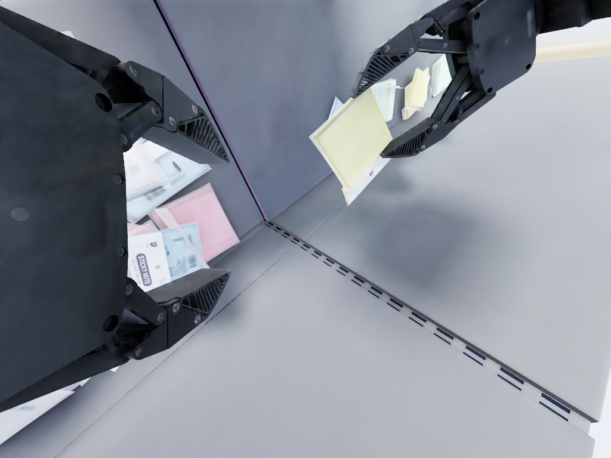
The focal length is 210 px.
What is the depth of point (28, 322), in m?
0.048
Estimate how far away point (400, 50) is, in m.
0.213
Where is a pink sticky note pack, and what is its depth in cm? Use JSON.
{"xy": [179, 209], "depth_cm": 26.9}
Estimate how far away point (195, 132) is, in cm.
13.0
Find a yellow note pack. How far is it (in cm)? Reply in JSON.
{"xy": [417, 92], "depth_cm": 51.6}
